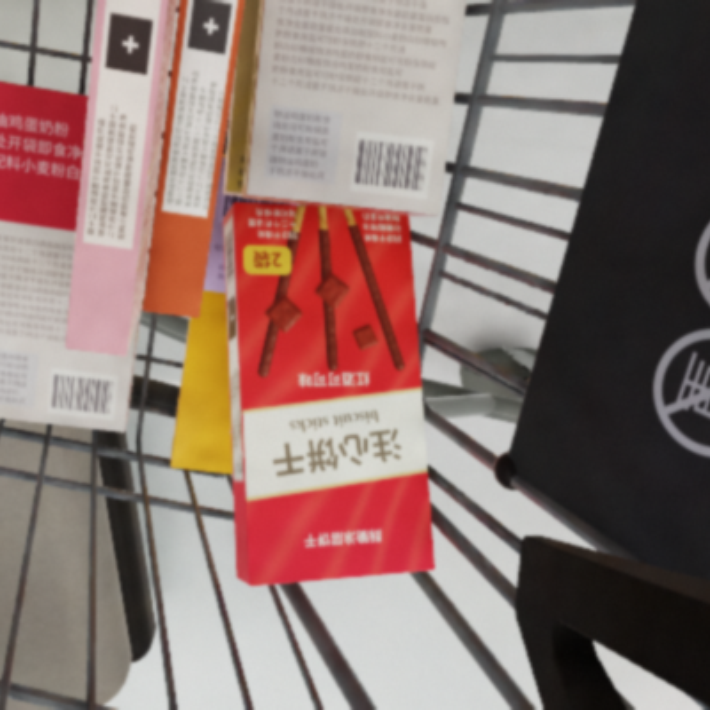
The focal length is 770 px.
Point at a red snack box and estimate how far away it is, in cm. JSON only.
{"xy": [311, 300], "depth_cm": 32.3}
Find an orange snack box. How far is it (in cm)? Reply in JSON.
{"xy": [189, 155], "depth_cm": 28.9}
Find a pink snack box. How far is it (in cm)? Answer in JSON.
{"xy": [137, 89], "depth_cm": 25.9}
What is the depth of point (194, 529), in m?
0.907
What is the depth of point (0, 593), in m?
0.708
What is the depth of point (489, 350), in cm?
80.7
